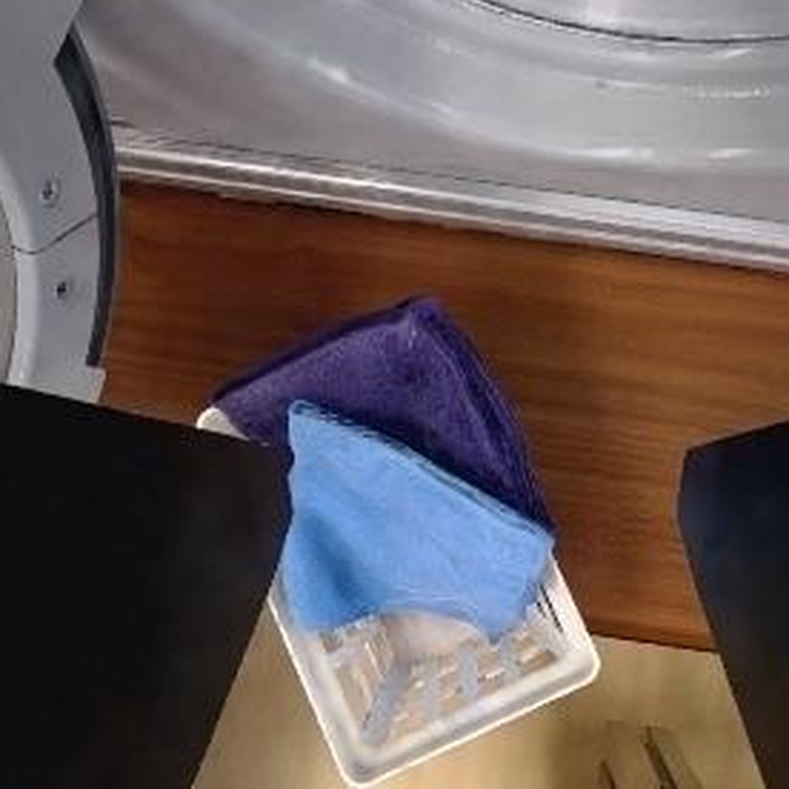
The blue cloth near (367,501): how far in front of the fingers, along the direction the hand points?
0.131 m along the approach axis.
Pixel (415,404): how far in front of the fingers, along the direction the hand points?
0.138 m along the approach axis.
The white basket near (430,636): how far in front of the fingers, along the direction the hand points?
0.146 m along the approach axis.
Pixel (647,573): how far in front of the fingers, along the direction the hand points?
0.163 m along the approach axis.
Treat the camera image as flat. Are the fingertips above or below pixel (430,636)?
The fingertips appear above pixel (430,636) in the camera image.
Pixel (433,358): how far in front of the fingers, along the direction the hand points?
0.138 m along the approach axis.
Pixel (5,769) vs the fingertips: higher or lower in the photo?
Pixel (5,769) is lower in the photo.
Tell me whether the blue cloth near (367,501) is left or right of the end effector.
The answer is left.
